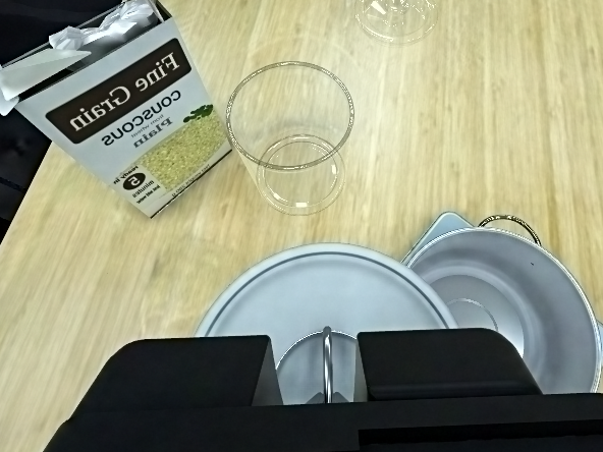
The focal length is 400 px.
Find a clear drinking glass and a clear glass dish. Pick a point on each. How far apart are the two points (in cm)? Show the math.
Clear drinking glass: at (270, 129), depth ~ 35.0 cm
Clear glass dish: at (384, 17), depth ~ 43.1 cm
Difference in the image plane ~ 17.0 cm
Depth difference = 43.1 - 35.0 = 8.1 cm
Straight-line distance = sqrt(difference in the image plane**2 + depth difference**2) = sqrt(17.0**2 + 8.1**2) = 18.8 cm
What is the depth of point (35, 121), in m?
0.208
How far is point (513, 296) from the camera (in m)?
0.290
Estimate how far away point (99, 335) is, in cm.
30.4
